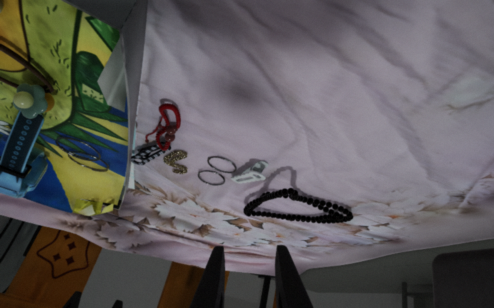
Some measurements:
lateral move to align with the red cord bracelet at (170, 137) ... Left: 6.7cm.
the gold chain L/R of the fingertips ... Left.
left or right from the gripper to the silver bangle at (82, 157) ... Left.
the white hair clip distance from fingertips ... 17.7cm.
